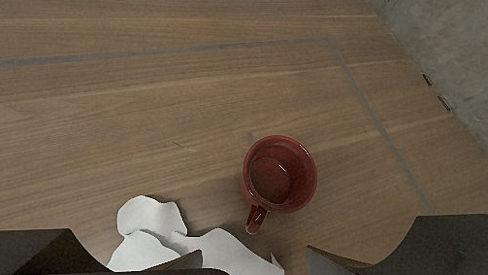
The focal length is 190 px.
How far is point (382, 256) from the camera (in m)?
0.285
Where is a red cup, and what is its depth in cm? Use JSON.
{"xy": [265, 179], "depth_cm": 29.4}
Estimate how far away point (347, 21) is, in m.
0.534
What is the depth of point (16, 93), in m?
0.280
